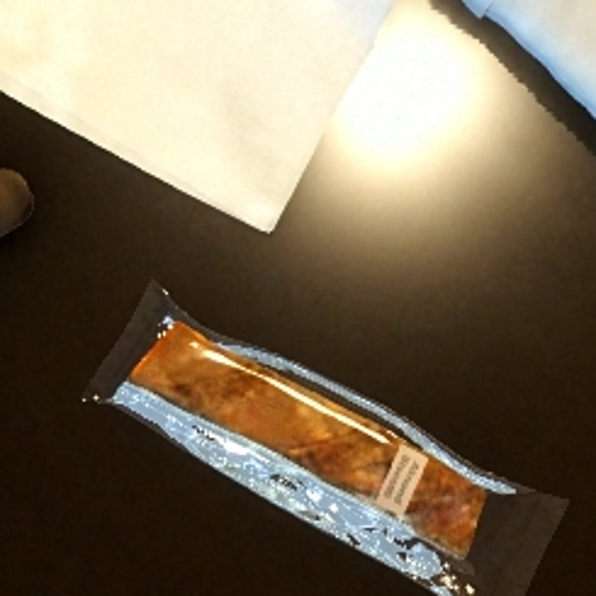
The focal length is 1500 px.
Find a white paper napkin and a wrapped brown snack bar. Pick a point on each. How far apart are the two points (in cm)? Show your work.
White paper napkin: at (210, 1), depth ≈ 54.4 cm
Wrapped brown snack bar: at (171, 375), depth ≈ 48.5 cm
Offset in the image plane ≈ 12.5 cm
Depth offset = 54.4 - 48.5 = 5.9 cm
Straight-line distance = √(offset in the image plane² + depth offset²) = √(12.5² + 5.9²) = 13.8 cm
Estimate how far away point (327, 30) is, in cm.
54.8
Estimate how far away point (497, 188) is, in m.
0.544
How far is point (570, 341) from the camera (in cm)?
53.3
